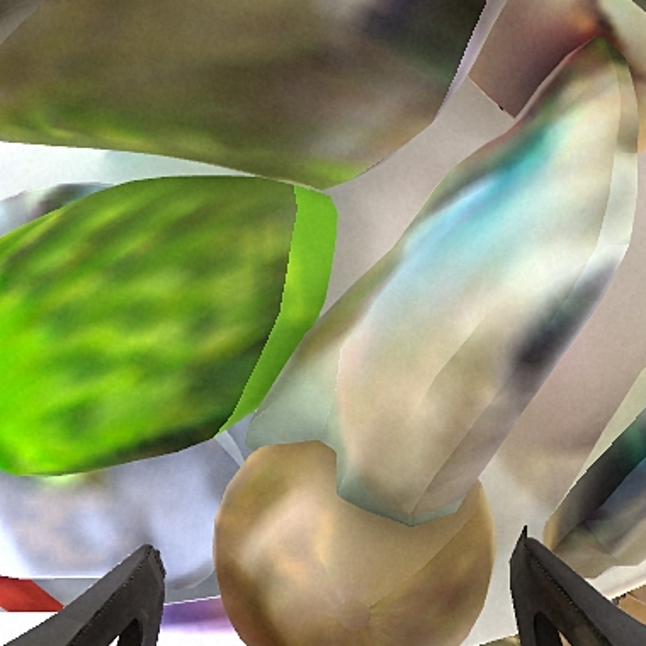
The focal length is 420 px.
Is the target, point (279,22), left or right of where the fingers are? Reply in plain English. Aligning the TCP with point (279,22) requires a shift to the left.
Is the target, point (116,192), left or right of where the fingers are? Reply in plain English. Aligning the TCP with point (116,192) requires a shift to the left.
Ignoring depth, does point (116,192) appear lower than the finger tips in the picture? No.
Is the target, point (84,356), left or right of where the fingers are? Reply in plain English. Aligning the TCP with point (84,356) requires a shift to the left.
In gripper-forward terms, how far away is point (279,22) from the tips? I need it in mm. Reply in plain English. The forward distance from the fingertips along the approach axis to point (279,22) is 21 millimetres.
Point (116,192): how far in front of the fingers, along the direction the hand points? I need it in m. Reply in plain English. Point (116,192) lies ahead of the gripper tips, along the gripper axis, by 0.030 metres.
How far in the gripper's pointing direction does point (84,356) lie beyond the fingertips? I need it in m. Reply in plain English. Projected onto the approach axis, the distance from the fingertips to point (84,356) comes to 0.009 metres.
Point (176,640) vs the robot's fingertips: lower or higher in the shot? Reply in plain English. In the shot, point (176,640) appears lower than the robot's fingertips.
